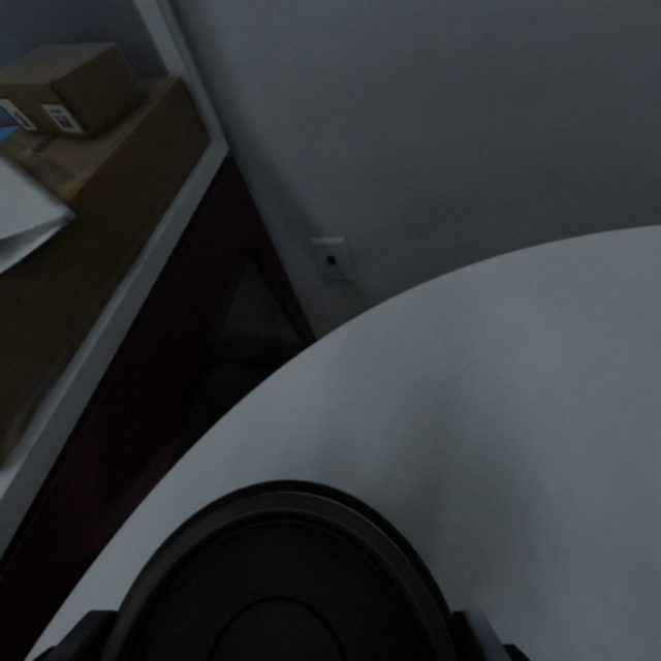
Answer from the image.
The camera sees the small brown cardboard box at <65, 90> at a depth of 31 cm.
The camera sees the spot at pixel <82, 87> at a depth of 32 cm.
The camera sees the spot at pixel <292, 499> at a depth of 8 cm.
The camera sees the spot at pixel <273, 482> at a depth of 9 cm.
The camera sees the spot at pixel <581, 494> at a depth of 18 cm.
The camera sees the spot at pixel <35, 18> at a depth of 38 cm.
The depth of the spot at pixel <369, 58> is 40 cm.
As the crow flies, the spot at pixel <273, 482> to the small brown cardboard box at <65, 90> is 41 cm.
